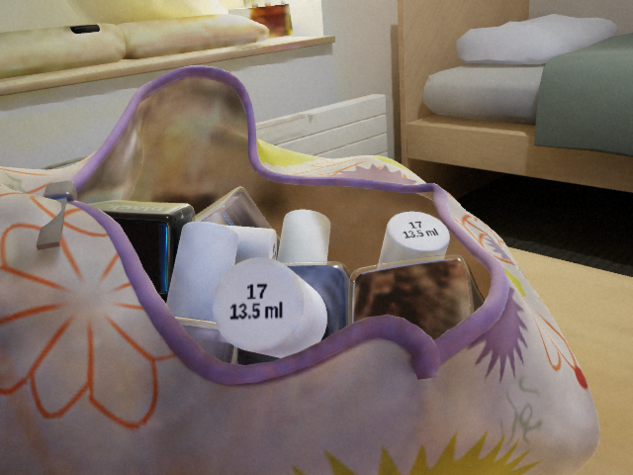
**Question:** the camera and the spot at pixel (37, 460) more than 2.6 inches apart? True or false?
**Answer:** true

**Question:** Is the camera more than 4 inches away from the spot at pixel (290, 177)? True or false?
**Answer:** true

**Question:** Which one is closer up, the spot at pixel (513, 317) or the spot at pixel (382, 229)?
**Answer:** spot at pixel (513, 317)

**Question:** Which is the more faraway one, the spot at pixel (95, 90) or the spot at pixel (539, 114)?
**Answer:** spot at pixel (539, 114)

**Question:** What's the distance from my viewpoint to the spot at pixel (115, 339), in inches? Digits only.
**Answer:** 4.7

**Question:** What is the distance between the spot at pixel (290, 177) and the spot at pixel (539, 114), measured point to point, in inches? Digits only.
**Answer:** 71.3

